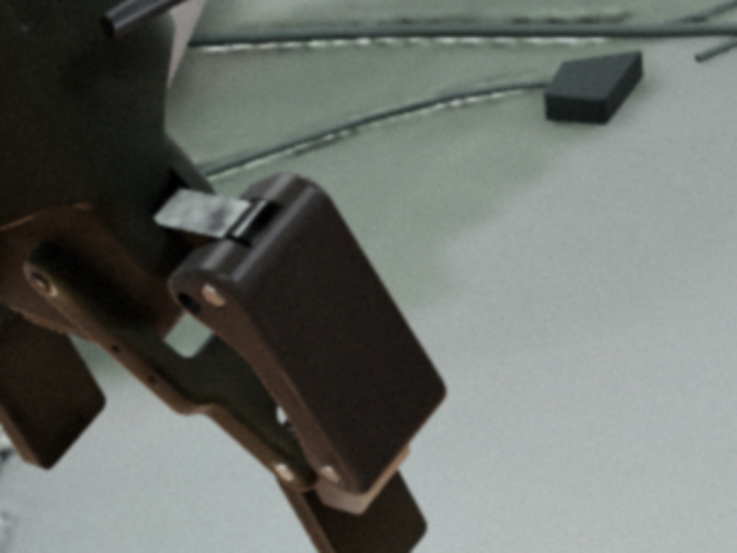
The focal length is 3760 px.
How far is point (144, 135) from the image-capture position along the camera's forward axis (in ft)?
2.22

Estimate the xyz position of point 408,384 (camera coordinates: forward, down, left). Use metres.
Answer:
(0.691, 0.020, -0.007)

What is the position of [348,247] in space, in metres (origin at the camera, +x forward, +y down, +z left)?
(0.675, -0.005, 0.004)

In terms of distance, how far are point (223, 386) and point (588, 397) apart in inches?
76.24

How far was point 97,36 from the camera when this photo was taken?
0.66 meters

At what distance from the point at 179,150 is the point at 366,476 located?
6.9cm

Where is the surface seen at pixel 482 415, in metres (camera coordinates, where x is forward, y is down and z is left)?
(2.624, 0.096, -0.080)

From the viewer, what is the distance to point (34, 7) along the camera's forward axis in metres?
0.65

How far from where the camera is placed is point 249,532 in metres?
2.52

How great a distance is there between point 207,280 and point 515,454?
1919 millimetres

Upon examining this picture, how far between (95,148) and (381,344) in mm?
64

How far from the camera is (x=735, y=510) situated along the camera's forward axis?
2.48 meters

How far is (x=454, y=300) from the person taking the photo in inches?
109.24

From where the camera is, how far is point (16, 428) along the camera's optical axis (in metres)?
0.79

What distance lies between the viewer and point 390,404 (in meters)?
0.69

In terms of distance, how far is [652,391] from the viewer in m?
2.63
